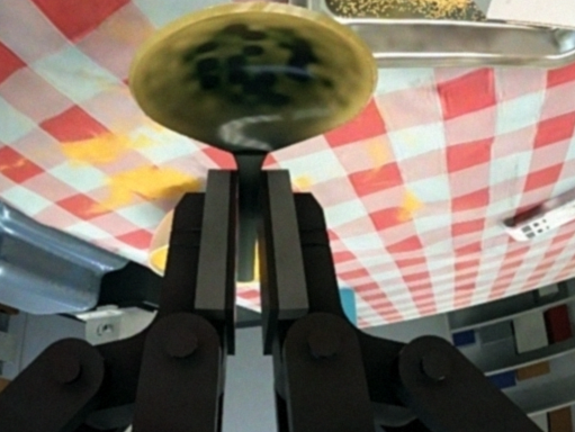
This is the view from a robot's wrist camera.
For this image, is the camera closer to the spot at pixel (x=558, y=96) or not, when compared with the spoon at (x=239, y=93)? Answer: no
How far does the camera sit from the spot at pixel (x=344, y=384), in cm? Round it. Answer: approx. 6 cm
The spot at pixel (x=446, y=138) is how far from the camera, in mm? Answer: approx. 272 mm
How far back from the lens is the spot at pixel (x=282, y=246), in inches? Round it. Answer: approx. 3 in
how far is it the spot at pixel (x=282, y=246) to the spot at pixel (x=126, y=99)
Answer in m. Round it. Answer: approx. 0.18 m
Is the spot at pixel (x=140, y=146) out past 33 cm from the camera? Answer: no
